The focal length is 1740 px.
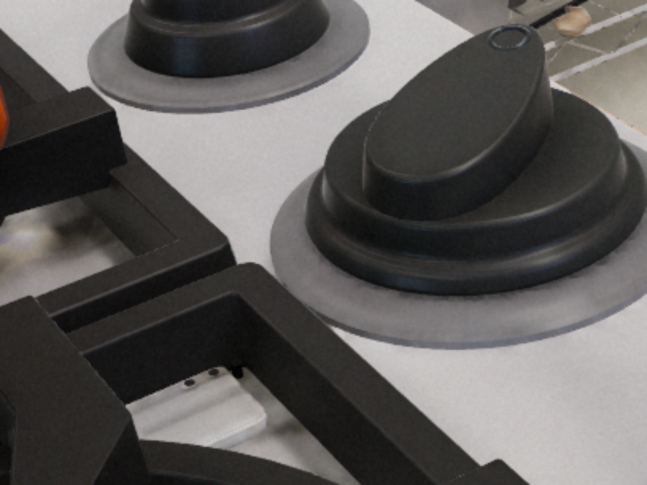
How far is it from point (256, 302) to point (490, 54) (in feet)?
0.175

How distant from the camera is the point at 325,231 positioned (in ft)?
0.791

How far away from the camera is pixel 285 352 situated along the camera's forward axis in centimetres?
21.4

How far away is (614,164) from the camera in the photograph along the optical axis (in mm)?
237

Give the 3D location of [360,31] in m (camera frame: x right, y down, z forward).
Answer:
(0.006, -0.037, 0.307)

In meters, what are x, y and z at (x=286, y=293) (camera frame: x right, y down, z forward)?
(-0.005, 0.006, 0.221)

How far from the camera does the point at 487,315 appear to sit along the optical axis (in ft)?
0.744

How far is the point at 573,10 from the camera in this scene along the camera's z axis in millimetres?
1280

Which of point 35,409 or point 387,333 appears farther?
point 387,333

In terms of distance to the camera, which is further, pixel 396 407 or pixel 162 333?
pixel 162 333

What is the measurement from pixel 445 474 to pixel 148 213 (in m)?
0.074

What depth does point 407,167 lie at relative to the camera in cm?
22.9

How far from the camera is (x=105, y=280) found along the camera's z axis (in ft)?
0.755

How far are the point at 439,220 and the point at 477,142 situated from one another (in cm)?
1.2

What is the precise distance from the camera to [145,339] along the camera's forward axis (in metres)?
0.220
